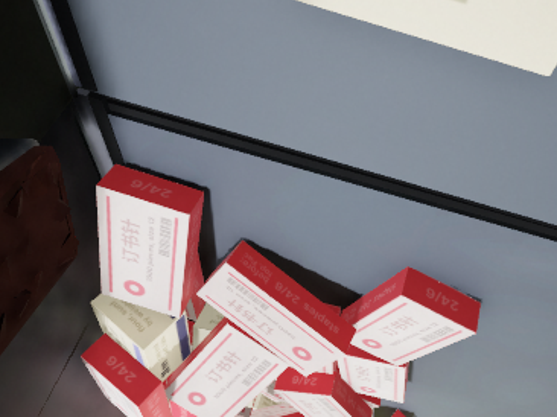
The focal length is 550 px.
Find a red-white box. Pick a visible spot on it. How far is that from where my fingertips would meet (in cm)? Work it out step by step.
Where the fingertips would meet: at (337, 197), depth ≈ 7.5 cm
Red-white box: at (212, 384), depth ≈ 28.3 cm
Forward = object depth − fingertip depth = 28.3 − 7.5 = 20.8 cm
Right of the fingertips ≈ -6.9 cm
Down from the fingertips ≈ 10.6 cm
Distance = √(forward² + right² + down²) = √(20.8² + (-6.9)² + 10.6²) = 24.3 cm
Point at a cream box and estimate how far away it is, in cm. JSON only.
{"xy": [166, 343], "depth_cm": 26.0}
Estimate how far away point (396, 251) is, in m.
0.224
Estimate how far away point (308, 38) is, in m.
0.147
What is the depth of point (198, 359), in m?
0.276
